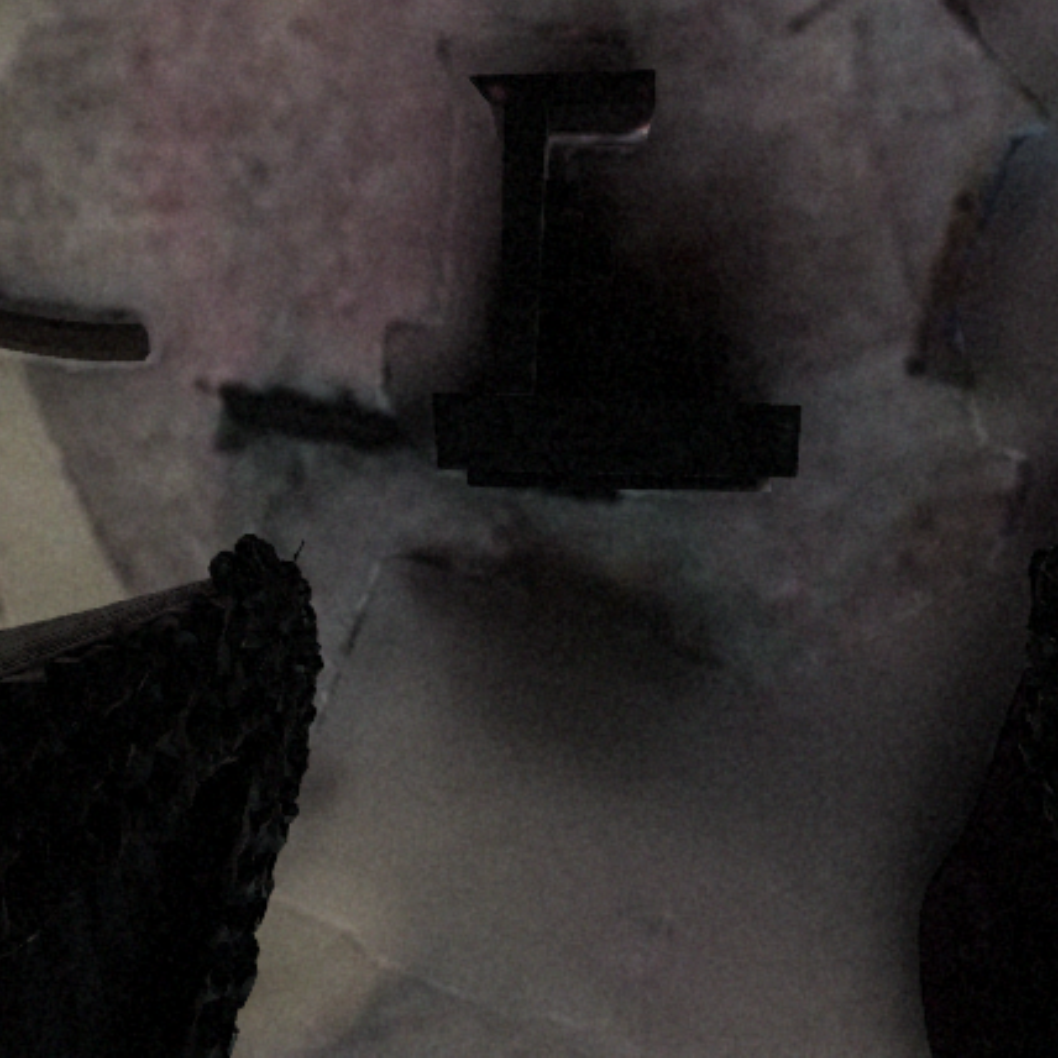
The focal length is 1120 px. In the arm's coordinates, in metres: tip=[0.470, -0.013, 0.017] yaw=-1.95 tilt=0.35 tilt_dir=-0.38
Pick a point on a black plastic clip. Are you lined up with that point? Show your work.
Black plastic clip: pixel (577, 438)
Spot straight below the gripper: (631, 553)
Error right in the image ~ -0.009 m
Error up in the image ~ 0.017 m
Image right, in the arm's axes = (cos(yaw), sin(yaw)) = (cos(-1.95), sin(-1.95)) = (-0.370, -0.929)
Image up, in the arm's axes = (-sin(yaw), cos(yaw)) = (0.929, -0.370)
Move = error right * image right + error up * image up = -0.009 * (-0.370, -0.929) + 0.017 * (0.929, -0.370) = (0.019, 0.002) m
Target = tip + move = (0.470, -0.013) + (0.019, 0.002) = (0.489, -0.011) m
Length of the move = sqrt(0.019**2 + 0.002**2) = 0.019 m
Lined up (within 0.02 m)? 0.019 < 0.02, so yes
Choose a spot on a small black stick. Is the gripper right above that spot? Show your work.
Small black stick: pixel (28, 330)
Spot straight below the gripper: (631, 553)
Error right in the image ~ -0.083 m
Error up in the image ~ 0.032 m
Image right, in the arm's axes = (cos(yaw), sin(yaw)) = (cos(-1.95), sin(-1.95)) = (-0.370, -0.929)
Image up, in the arm's axes = (-sin(yaw), cos(yaw)) = (0.929, -0.370)
Move = error right * image right + error up * image up = -0.083 * (-0.370, -0.929) + 0.032 * (0.929, -0.370) = (0.060, 0.065) m
Target = tip + move = (0.470, -0.013) + (0.060, 0.065) = (0.530, 0.052) m
Length of the move = sqrt(0.060**2 + 0.065**2) = 0.088 m
Lined up (within 0.02 m)? 0.088 >= 0.02, so no
